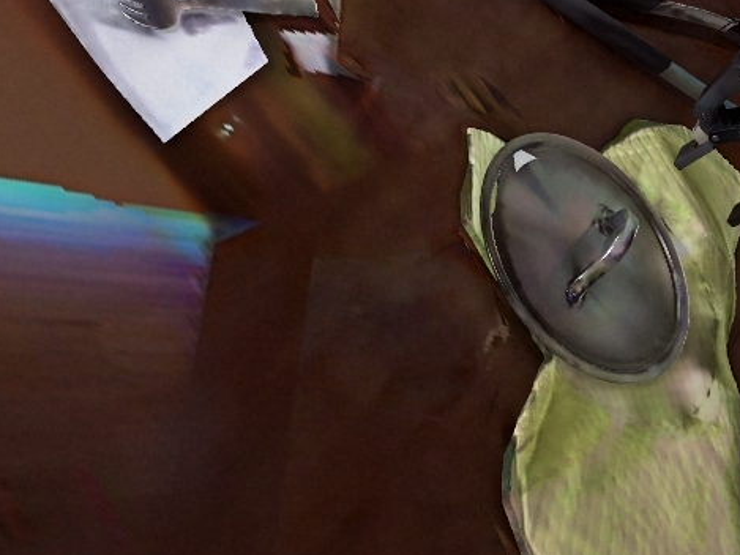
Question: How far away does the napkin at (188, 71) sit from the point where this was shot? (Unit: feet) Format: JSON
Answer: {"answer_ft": 8.7}

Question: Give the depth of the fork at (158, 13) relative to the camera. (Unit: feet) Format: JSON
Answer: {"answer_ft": 8.7}

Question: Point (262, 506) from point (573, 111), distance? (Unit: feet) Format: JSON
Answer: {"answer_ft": 1.7}

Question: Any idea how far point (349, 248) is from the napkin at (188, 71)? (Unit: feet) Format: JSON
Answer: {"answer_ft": 0.5}

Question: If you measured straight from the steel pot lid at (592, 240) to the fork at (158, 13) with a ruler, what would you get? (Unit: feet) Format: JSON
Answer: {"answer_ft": 1.3}

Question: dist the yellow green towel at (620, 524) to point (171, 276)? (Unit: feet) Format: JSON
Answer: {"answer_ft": 1.3}

